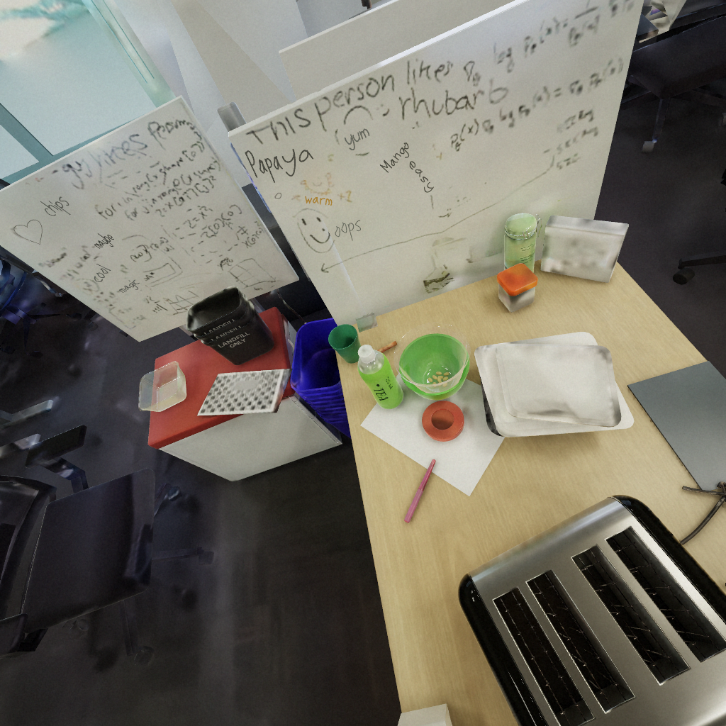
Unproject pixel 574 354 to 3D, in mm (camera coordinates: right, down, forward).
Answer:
(384, -15, 677)

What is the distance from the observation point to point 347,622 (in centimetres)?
133.0

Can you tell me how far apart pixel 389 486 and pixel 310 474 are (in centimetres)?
95.9

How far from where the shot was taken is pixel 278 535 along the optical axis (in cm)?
157.0

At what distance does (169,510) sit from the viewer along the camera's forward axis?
70.70 inches

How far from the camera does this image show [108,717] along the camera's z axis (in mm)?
1404

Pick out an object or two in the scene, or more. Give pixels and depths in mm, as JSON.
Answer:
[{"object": "clear tub", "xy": [167, 391], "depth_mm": 1403}, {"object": "white carton", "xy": [568, 248], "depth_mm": 858}, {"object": "black bins", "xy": [238, 339], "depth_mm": 1254}, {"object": "dark flat rectangular slab", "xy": [695, 422], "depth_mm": 675}, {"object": "red ring", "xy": [451, 420], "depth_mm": 804}]

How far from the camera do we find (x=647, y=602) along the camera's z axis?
1.433ft

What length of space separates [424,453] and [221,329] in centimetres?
76.3

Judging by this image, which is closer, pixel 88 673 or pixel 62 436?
pixel 62 436

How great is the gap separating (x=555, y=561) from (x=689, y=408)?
44.6 cm

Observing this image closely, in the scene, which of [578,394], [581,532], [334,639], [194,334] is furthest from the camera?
[334,639]

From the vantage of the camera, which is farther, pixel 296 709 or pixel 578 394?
pixel 296 709

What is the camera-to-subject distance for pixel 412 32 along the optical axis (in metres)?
0.83

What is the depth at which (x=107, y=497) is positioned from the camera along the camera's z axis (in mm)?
1425

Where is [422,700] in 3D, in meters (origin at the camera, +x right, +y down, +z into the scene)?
(0.094, 0.539, 0.594)

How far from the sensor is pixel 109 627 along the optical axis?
158.4 cm

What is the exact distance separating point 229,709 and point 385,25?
2.07m
